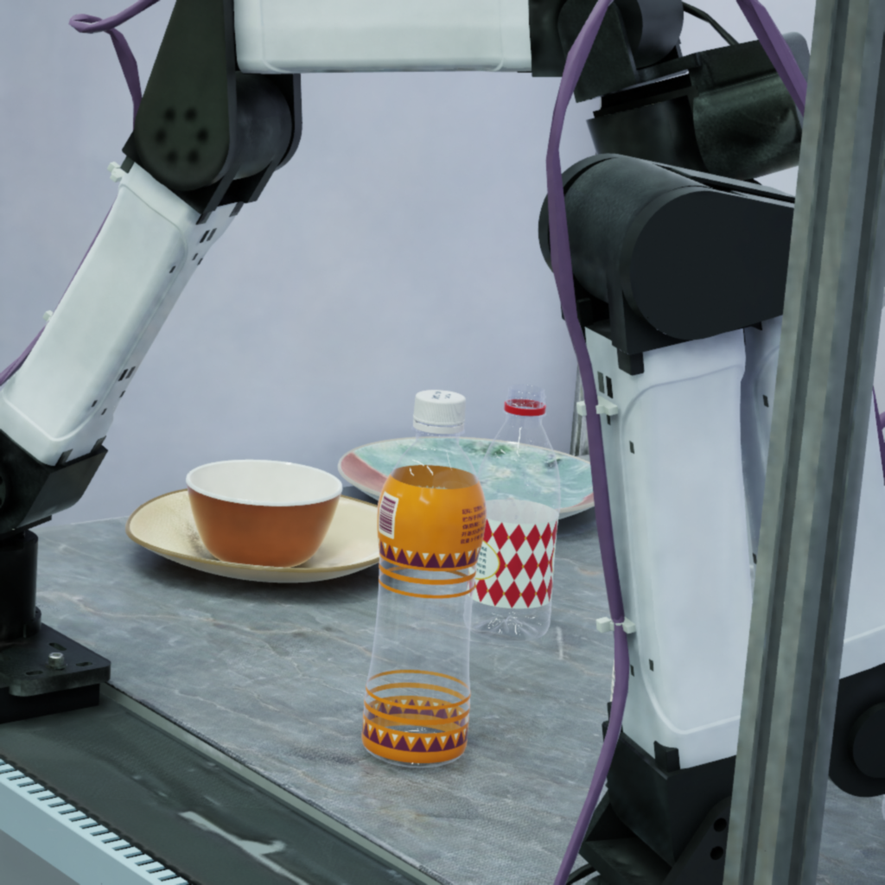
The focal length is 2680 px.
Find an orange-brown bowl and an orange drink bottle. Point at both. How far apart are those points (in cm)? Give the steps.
Orange-brown bowl: pixel (290, 496), depth: about 198.7 cm
Orange drink bottle: pixel (414, 540), depth: about 154.8 cm
Difference in the image plane: about 9.7 cm
Depth difference = 198.7 - 154.8 = 43.9 cm
Total distance = sqrt(difference in the image plane^2 + depth difference^2) = sqrt(9.7^2 + 43.9^2) = 45.0 cm
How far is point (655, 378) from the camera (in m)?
1.119
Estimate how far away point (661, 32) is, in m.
1.434
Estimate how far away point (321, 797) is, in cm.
153.4
